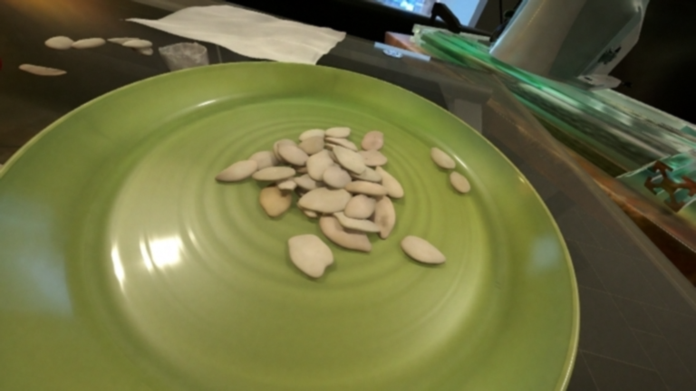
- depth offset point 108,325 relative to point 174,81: -0.055 metres
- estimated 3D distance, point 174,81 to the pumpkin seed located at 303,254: 0.111 metres
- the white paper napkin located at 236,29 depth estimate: 0.232 metres
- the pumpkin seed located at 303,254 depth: 0.072 metres
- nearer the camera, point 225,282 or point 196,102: point 225,282
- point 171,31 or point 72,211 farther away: point 171,31
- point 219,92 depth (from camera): 0.125 metres
